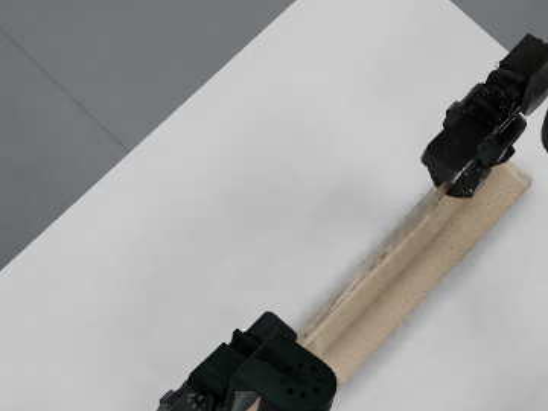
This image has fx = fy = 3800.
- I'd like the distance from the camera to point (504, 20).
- 18.9 ft
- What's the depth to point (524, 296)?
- 15.1 ft
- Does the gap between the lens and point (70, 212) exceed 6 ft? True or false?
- true
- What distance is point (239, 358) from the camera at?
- 13.2 ft
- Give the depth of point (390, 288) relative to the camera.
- 14.8 ft
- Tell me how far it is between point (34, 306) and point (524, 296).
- 2.0 ft
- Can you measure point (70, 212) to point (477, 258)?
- 1.7 ft
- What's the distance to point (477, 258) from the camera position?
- 15.1 ft
